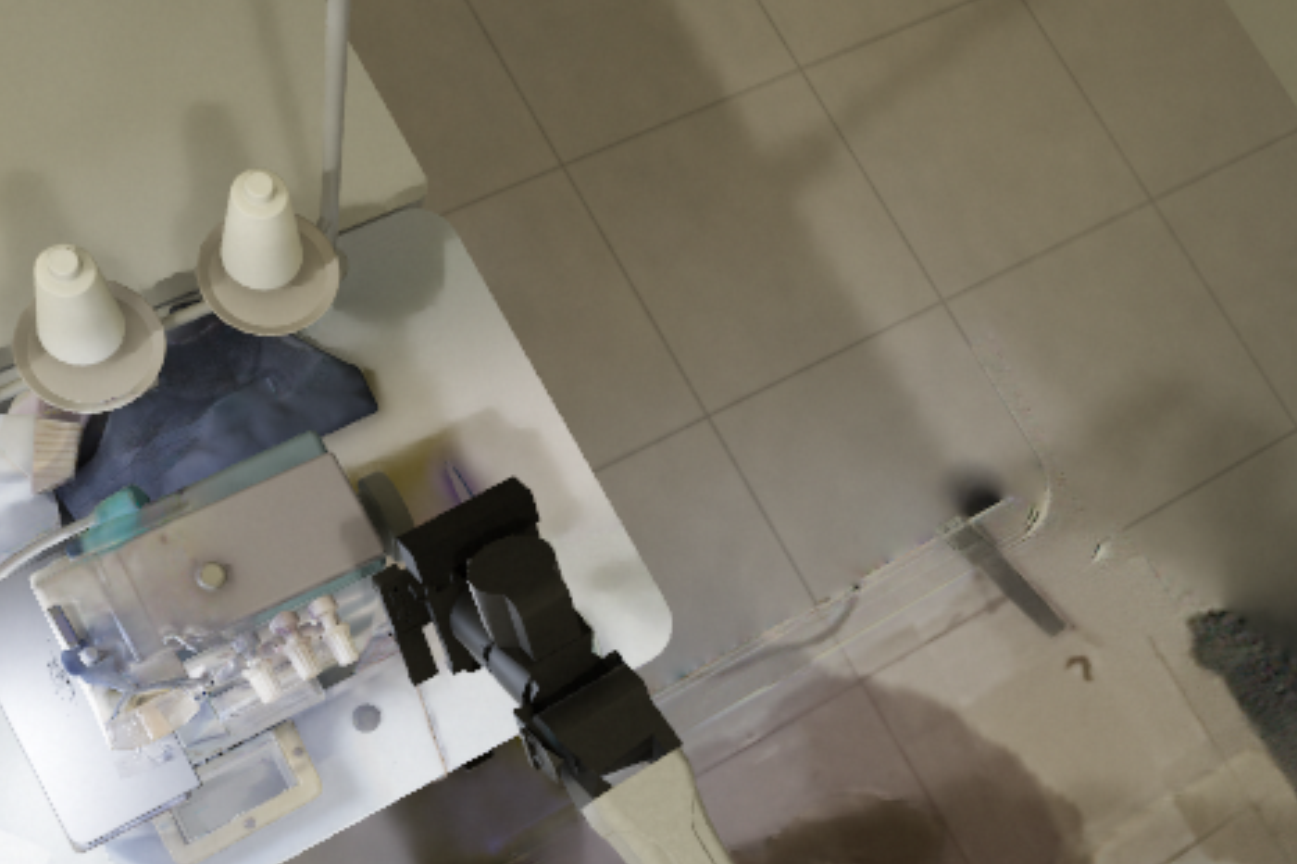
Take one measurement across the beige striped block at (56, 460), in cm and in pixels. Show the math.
True span: about 5.9 cm
Endpoints: (55, 488), (58, 420)
Span in pixels = sqrt((58 - 55)^2 + (488 - 420)^2) = 68 px
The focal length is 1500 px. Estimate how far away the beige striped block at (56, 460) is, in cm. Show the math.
Distance from the camera = focal length * true span / span in pixels = 1500 * 5.9 / 68 = 130.1 cm
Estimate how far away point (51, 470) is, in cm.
127.6
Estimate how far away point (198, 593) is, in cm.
110.0
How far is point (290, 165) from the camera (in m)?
1.44
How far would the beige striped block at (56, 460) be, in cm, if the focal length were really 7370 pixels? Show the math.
Distance from the camera = focal length * true span / span in pixels = 7370 * 5.9 / 68 = 639.5 cm
